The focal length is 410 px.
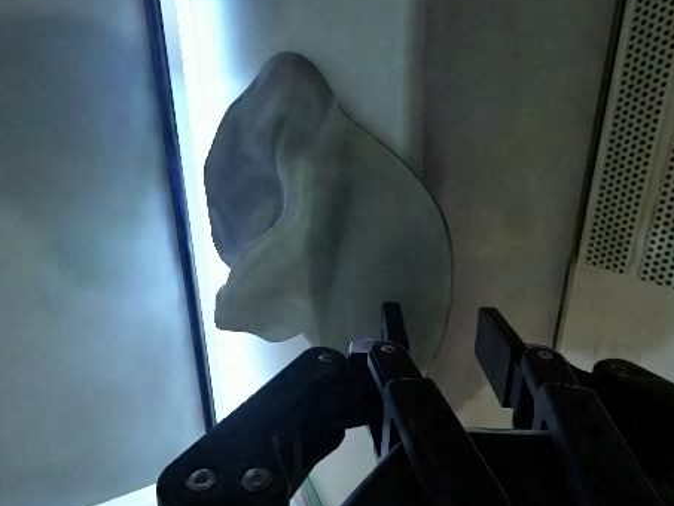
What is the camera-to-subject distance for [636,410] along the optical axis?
0.354 feet

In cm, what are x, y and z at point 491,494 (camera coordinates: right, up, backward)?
(2.5, -3.9, -6.4)

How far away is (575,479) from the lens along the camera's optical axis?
0.071 meters

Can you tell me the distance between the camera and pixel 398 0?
16.8 cm

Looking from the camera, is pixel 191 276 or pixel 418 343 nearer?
pixel 418 343

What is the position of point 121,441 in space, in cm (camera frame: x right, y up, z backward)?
(-27.7, -24.2, -53.7)

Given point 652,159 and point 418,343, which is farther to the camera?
point 652,159

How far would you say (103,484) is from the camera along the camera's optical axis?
0.540 meters

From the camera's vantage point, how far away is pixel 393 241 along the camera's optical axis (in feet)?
0.586

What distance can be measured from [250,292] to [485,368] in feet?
0.433

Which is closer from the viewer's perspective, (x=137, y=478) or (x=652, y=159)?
(x=652, y=159)

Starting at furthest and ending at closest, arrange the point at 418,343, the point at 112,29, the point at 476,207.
the point at 112,29 → the point at 476,207 → the point at 418,343

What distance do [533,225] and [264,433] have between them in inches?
9.64

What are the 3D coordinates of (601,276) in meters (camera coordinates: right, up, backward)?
(0.187, -0.016, -0.277)

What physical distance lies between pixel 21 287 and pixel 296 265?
392mm

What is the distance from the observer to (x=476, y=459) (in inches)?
2.83

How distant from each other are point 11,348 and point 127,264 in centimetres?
14.4

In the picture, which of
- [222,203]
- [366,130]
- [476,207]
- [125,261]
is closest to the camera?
[366,130]

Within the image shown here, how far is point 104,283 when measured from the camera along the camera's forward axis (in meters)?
0.485

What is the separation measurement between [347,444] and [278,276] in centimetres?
14.3

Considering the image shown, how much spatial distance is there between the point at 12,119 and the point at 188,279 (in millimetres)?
235

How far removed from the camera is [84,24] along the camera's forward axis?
423mm

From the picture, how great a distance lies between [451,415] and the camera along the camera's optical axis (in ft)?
0.274
